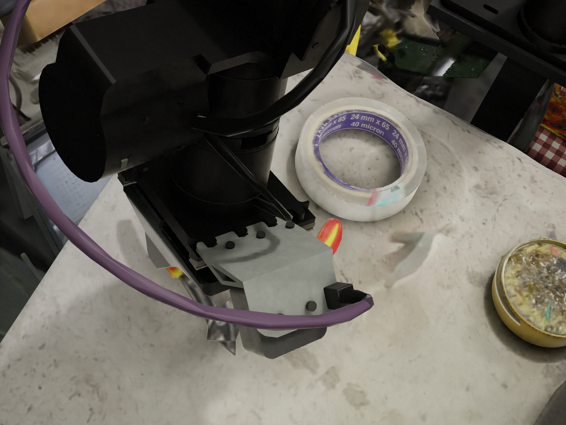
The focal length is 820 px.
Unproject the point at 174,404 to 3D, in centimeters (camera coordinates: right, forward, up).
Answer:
(-7.3, 55.3, -12.9)

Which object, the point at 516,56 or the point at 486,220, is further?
the point at 516,56

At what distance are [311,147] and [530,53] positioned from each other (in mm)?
239

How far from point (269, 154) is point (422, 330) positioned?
222 millimetres

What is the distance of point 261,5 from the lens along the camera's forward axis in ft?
1.165

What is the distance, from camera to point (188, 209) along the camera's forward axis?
0.464m

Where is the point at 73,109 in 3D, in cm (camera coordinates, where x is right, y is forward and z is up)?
(-9.4, 36.6, 4.6)

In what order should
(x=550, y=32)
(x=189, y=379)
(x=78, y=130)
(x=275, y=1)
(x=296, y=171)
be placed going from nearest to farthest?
(x=275, y=1) < (x=78, y=130) < (x=189, y=379) < (x=296, y=171) < (x=550, y=32)

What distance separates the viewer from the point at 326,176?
0.627 metres

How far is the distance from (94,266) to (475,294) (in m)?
0.285

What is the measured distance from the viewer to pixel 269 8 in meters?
0.351

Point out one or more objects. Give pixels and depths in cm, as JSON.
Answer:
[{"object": "clear tape roll", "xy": [353, 202], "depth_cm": 61.9}]

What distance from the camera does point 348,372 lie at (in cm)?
58.0

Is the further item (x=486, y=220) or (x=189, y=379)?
(x=486, y=220)

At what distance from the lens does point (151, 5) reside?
0.373 m

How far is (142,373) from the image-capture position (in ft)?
1.838

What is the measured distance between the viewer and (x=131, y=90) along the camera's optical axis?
35.1 centimetres

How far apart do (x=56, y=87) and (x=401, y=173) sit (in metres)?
0.354
